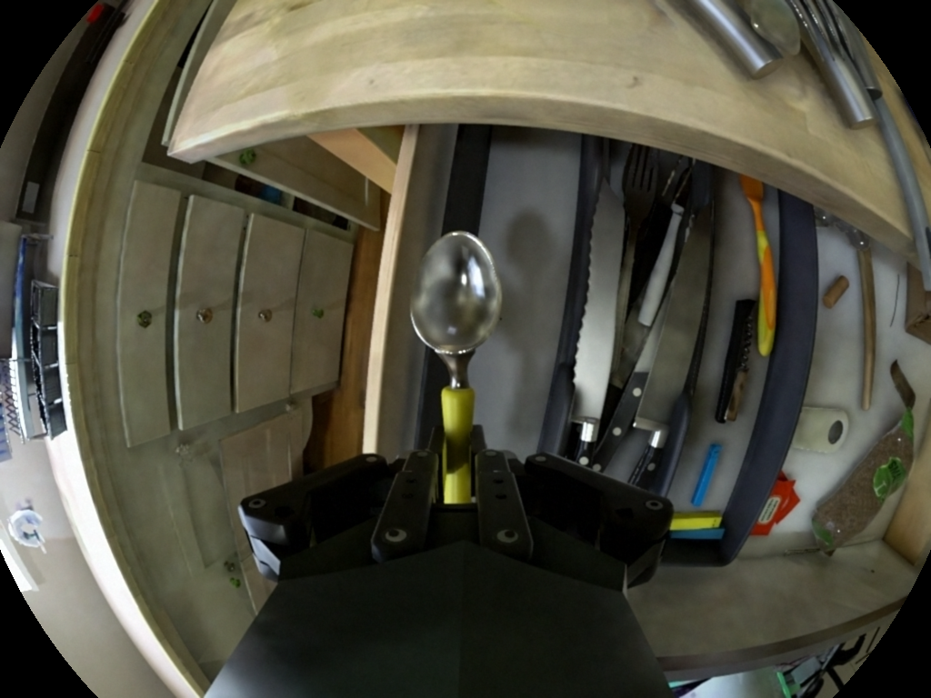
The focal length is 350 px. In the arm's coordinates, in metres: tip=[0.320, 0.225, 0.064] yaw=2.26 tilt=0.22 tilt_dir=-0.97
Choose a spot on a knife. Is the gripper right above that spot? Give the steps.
Knife: at (587, 371)
Where the gripper would land: (496, 389)
Gap right in the picture ≈ 0.077 m
Gap up in the picture ≈ 0.023 m
Picture right, in the arm's axes = (cos(yaw), sin(yaw)) = (cos(2.26), sin(2.26)) = (-0.636, 0.772)
Picture up, in the arm's axes = (-sin(yaw), cos(yaw)) = (-0.772, -0.636)
Move = gap right * picture right + gap up * picture up = 0.077 * (-0.636, 0.772) + 0.023 * (-0.772, -0.636) = (-0.067, 0.045) m
Target = tip + move = (0.320, 0.225) + (-0.067, 0.045) = (0.253, 0.270) m
Distance to move = sqrt((-0.067)^2 + 0.045^2) = 0.081 m
Lined up (within 0.02 m)? 0.081 >= 0.02, so no
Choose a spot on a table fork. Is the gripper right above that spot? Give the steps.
Table fork: at (635, 210)
Where the gripper would land: (496, 389)
Gap right in the picture ≈ 0.121 m
Gap up in the picture ≈ 0.157 m
Picture right, in the arm's axes = (cos(yaw), sin(yaw)) = (cos(2.26), sin(2.26)) = (-0.636, 0.772)
Picture up, in the arm's axes = (-sin(yaw), cos(yaw)) = (-0.772, -0.636)
Move = gap right * picture right + gap up * picture up = 0.121 * (-0.636, 0.772) + 0.157 * (-0.772, -0.636) = (-0.198, -0.006) m
Target = tip + move = (0.320, 0.225) + (-0.198, -0.006) = (0.122, 0.219) m
Distance to move = sqrt((-0.198)^2 + (-0.006)^2) = 0.198 m
Lined up (within 0.02 m)? 0.198 >= 0.02, so no
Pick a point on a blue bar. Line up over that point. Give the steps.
Blue bar: at (711, 454)
Where the gripper would land: (496, 389)
Gap right in the picture ≈ 0.209 m
Gap up in the picture ≈ -0.057 m
Picture right, in the arm's axes = (cos(yaw), sin(yaw)) = (cos(2.26), sin(2.26)) = (-0.636, 0.772)
Picture up, in the arm's axes = (-sin(yaw), cos(yaw)) = (-0.772, -0.636)
Move = gap right * picture right + gap up * picture up = 0.209 * (-0.636, 0.772) + (-0.057) * (-0.772, -0.636) = (-0.089, 0.198) m
Target = tip + move = (0.320, 0.225) + (-0.089, 0.198) = (0.231, 0.423) m
Distance to move = sqrt((-0.089)^2 + 0.198^2) = 0.217 m
Lined up already (within 0.02 m)? 0.217 >= 0.02, so no
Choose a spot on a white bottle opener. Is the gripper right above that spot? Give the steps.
White bottle opener: at (815, 419)
Where the gripper would land: (496, 389)
Gap right in the picture ≈ 0.355 m
Gap up in the picture ≈ -0.032 m
Picture right, in the arm's axes = (cos(yaw), sin(yaw)) = (cos(2.26), sin(2.26)) = (-0.636, 0.772)
Picture up, in the arm's axes = (-sin(yaw), cos(yaw)) = (-0.772, -0.636)
Move = gap right * picture right + gap up * picture up = 0.355 * (-0.636, 0.772) + (-0.032) * (-0.772, -0.636) = (-0.201, 0.294) m
Target = tip + move = (0.320, 0.225) + (-0.201, 0.294) = (0.119, 0.519) m
Distance to move = sqrt((-0.201)^2 + 0.294^2) = 0.356 m
Lined up (within 0.02 m)? 0.356 >= 0.02, so no
